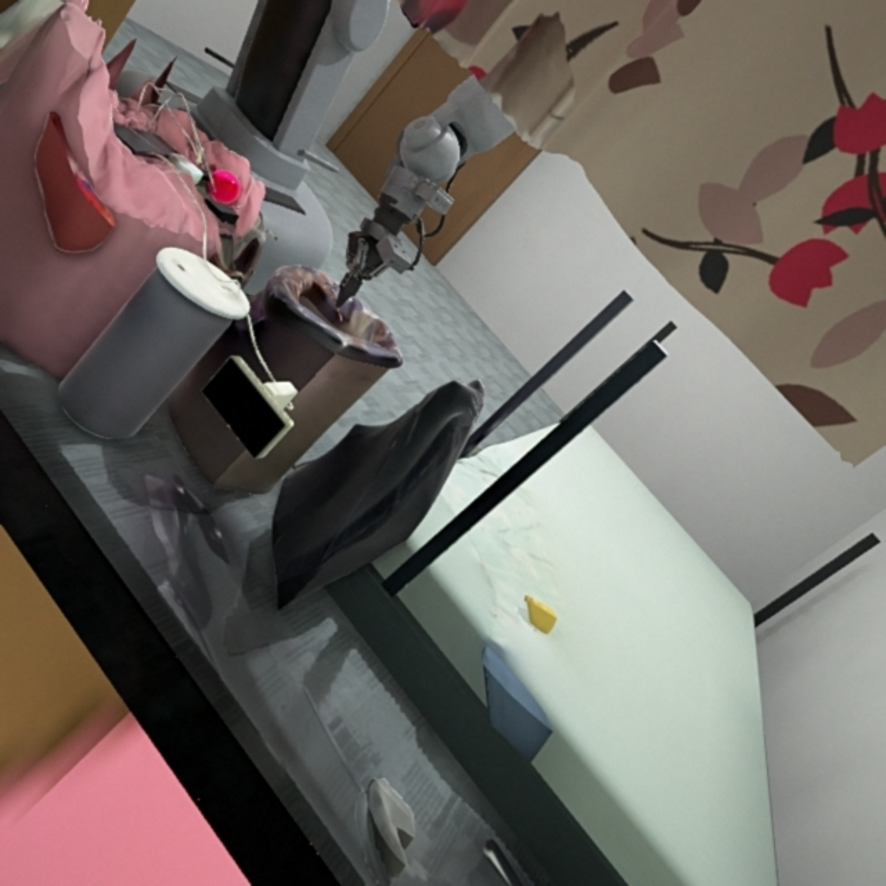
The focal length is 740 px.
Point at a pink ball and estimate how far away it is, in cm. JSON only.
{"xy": [226, 193], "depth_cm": 125.7}
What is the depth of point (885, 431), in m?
0.729
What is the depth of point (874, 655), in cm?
213.5
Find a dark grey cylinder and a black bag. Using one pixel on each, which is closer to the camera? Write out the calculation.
Dark grey cylinder: pixel (108, 391), depth ≈ 105.9 cm
Black bag: pixel (321, 518), depth ≈ 121.3 cm
Depths: 105.9 < 121.3
Closer to the camera: dark grey cylinder
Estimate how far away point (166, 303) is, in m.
0.993
